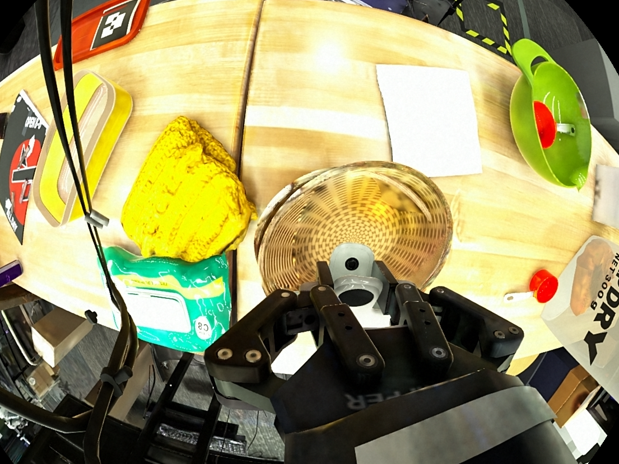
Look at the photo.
Input: For this image, is the green bowl at column 552, row 167 less than 0.21 metres away from the camera? (Y/N)
Output: N
Input: i need the depth for the yellow cloth at column 195, row 215
Roughly is fine.
Output: 0.28 metres
Input: What is the distance between the camera and the wicker basket at column 406, row 202? Roughly is fine.
Output: 0.27 metres
Input: As seen in the photo, which lies farther from the camera: the white paper napkin at column 420, row 105 or the spot at column 465, row 312?
Output: the white paper napkin at column 420, row 105
